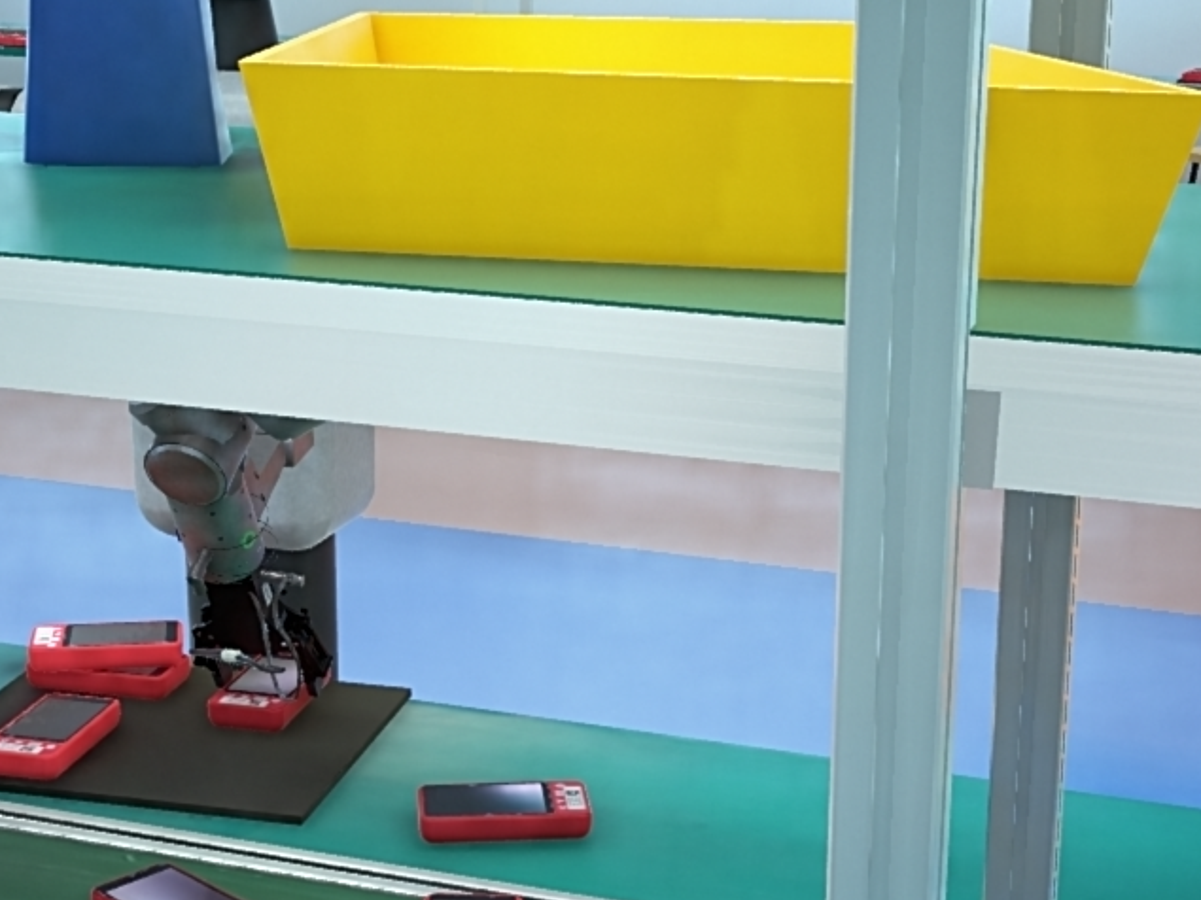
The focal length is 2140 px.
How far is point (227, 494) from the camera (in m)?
1.52
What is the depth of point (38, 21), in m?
1.08
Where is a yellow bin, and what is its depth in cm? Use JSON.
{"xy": [574, 176], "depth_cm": 84.7}
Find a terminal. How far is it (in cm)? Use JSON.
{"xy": [509, 800], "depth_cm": 151.6}
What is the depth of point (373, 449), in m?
1.85
